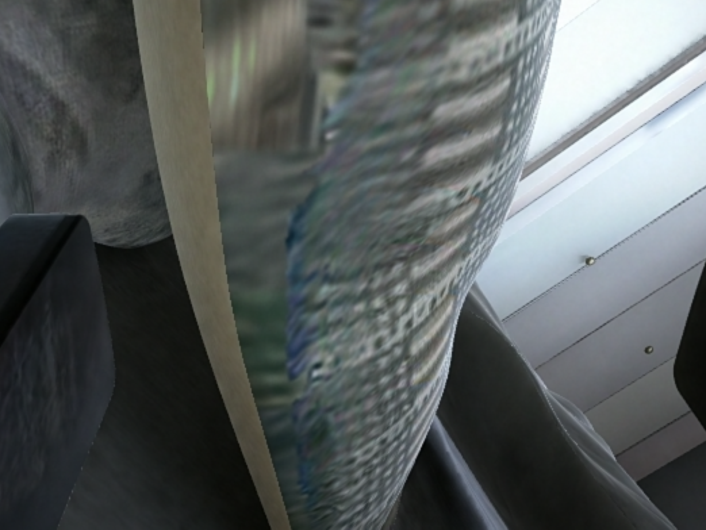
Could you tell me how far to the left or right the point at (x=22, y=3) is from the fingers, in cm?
8.8 centimetres left.
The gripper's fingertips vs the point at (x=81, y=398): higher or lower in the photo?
Higher.
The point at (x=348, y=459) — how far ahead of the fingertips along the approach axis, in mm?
71 millimetres.
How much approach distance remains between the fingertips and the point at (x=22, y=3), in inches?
4.8 inches.
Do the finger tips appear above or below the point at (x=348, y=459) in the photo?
Above.
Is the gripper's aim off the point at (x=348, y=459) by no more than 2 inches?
Nope.
